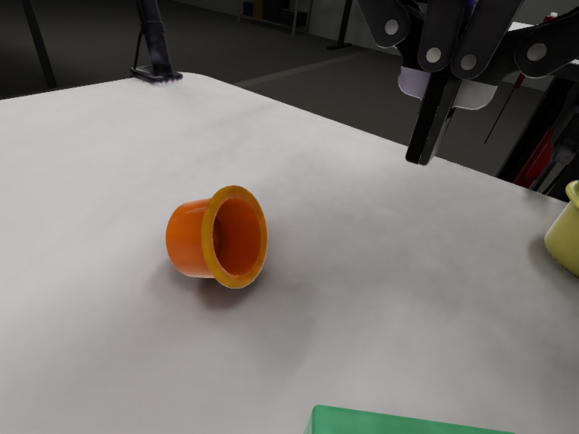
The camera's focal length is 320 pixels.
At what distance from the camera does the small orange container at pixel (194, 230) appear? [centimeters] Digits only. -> 14.9
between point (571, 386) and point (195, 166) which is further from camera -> point (195, 166)
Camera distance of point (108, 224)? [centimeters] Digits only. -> 20.3
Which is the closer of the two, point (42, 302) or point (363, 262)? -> point (42, 302)
